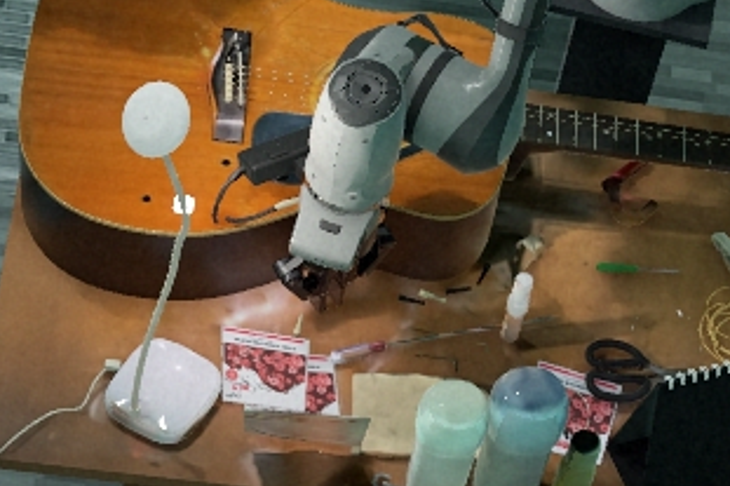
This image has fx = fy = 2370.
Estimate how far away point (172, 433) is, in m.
2.374
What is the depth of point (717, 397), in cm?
234.9
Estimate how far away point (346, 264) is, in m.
2.286
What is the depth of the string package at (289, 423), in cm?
237.0
